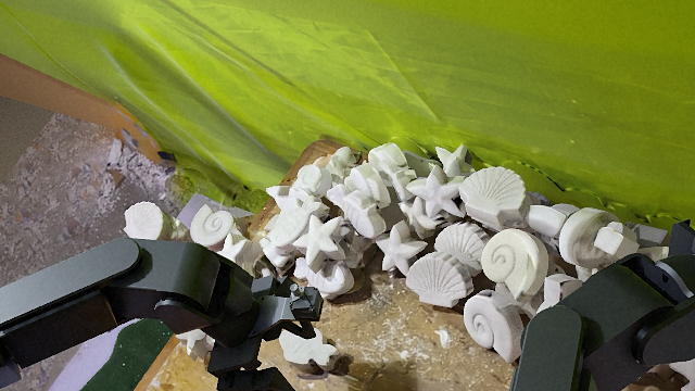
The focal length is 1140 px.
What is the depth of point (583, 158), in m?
1.139
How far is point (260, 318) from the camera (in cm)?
113.0
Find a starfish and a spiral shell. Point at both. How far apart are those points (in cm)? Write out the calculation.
Starfish: pixel (319, 250), depth ~ 129.6 cm
Spiral shell: pixel (512, 260), depth ~ 118.8 cm
Offset across the image ~ 20.3 cm
Depth offset = 129.6 - 118.8 = 10.8 cm
Distance = sqrt(offset across the image**2 + depth offset**2) = sqrt(20.3**2 + 10.8**2) = 23.0 cm
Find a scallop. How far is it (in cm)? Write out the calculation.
Position in the image: (494, 199)
Edge pixels: (464, 205), (525, 187)
Apparent size = sqrt((525 - 464)**2 + (205 - 187)**2) = 64 px
Actual size ~ 6.6 cm
Distance from the camera = focal length * actual size / apparent size = 1140 * 6.6 / 64 = 117.6 cm
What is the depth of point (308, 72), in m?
1.358
